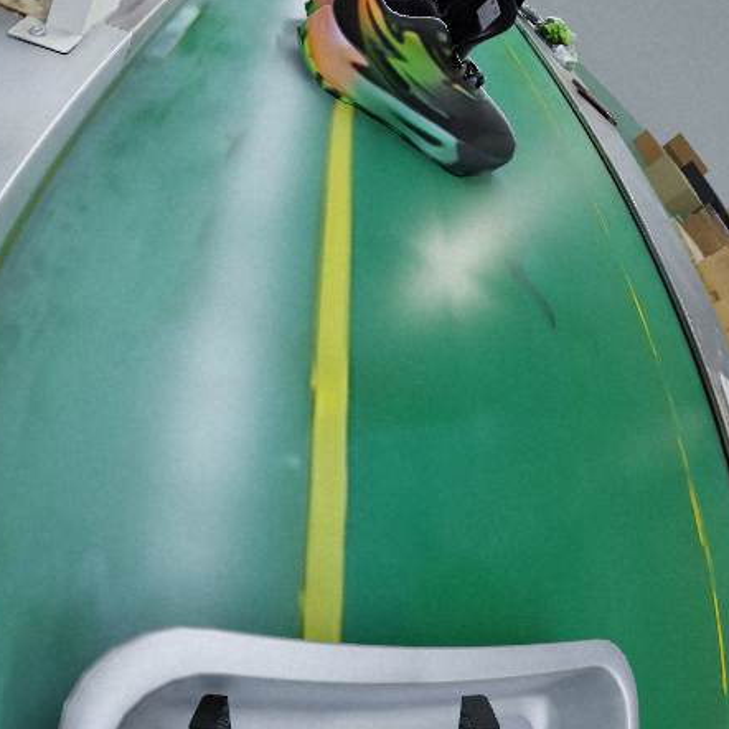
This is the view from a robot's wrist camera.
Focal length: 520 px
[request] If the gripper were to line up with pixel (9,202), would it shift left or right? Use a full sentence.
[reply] Measured against the claw, pixel (9,202) lies left.
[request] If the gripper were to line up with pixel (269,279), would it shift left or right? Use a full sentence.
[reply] Measured against the claw, pixel (269,279) lies left.
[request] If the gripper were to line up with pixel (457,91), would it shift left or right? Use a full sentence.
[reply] Measured against the claw, pixel (457,91) lies right.
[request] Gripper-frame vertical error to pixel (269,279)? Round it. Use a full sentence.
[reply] For the arm to point straight at pixel (269,279), its up/down shift in the gripper's own frame is 0.16m up.
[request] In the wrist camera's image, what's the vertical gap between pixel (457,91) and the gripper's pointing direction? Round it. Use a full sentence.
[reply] For the arm to point straight at pixel (457,91), its up/down shift in the gripper's own frame is 0.35m up.
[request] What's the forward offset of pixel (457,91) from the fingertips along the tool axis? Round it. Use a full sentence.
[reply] The forward distance from the fingertips along the gripper's axis to pixel (457,91) is 0.26m.
